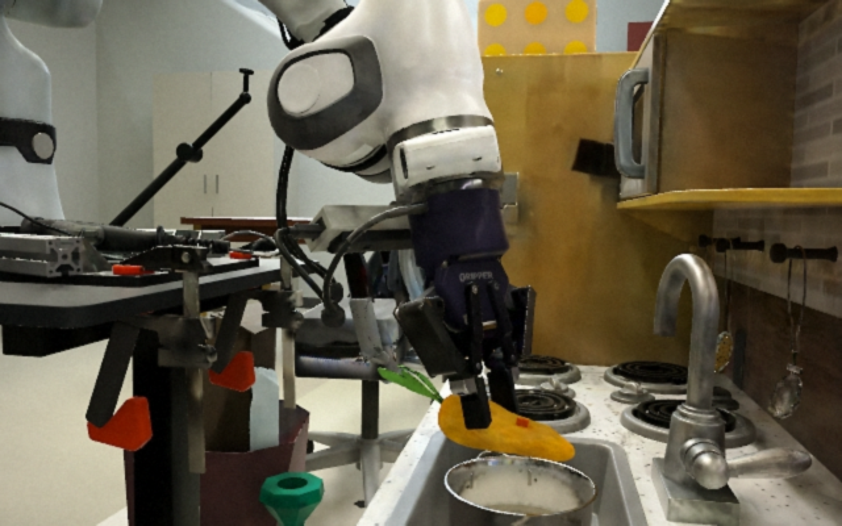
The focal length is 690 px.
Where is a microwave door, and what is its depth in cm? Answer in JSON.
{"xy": [634, 165], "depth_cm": 71.5}
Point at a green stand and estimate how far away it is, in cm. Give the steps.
Pixel: (300, 497)
Edge pixels: (259, 499), (322, 499)
Size in pixels = 322 - 259 = 63 px
Physical size ≈ 13.0 cm
Distance = focal length × physical size / size in pixels = 690 × 13.0 / 63 = 142.4 cm
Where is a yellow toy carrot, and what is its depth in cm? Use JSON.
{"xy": [555, 447], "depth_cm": 47.2}
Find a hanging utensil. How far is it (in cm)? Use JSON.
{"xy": [792, 389], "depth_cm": 57.5}
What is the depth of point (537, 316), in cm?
103.5
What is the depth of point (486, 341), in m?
0.546
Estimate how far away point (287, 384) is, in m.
1.001
